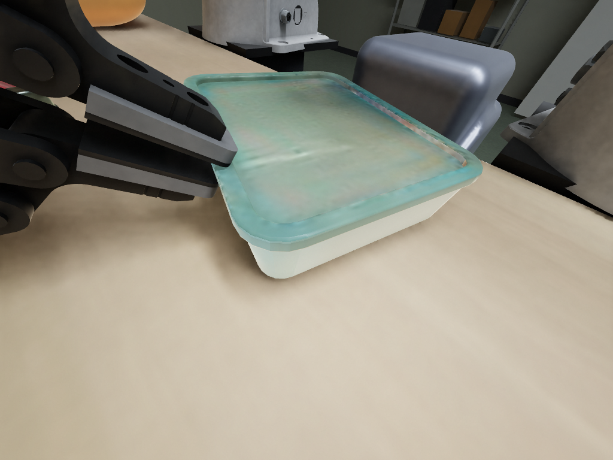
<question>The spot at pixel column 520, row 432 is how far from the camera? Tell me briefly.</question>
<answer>6.6 centimeters or so.</answer>
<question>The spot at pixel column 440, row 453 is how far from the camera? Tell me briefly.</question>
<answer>6.1 centimeters or so.</answer>
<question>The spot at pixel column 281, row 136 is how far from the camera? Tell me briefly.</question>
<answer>10.3 centimeters or so.</answer>
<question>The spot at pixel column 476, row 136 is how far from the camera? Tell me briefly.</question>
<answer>37.6 centimeters or so.</answer>
